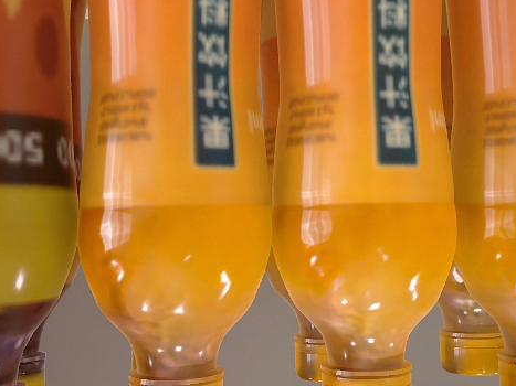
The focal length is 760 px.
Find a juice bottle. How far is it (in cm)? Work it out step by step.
Pixel: (190, 30)
Endpoints: (81, 165), (267, 165)
Size in pixels = 267 - 81 = 186 px
Physical size ~ 5.9 cm
Depth = focal length * physical size / size in pixels = 760 * 5.9 / 186 = 24.1 cm
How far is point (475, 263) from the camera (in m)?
0.266
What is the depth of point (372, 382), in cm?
24.7
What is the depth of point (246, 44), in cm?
24.9
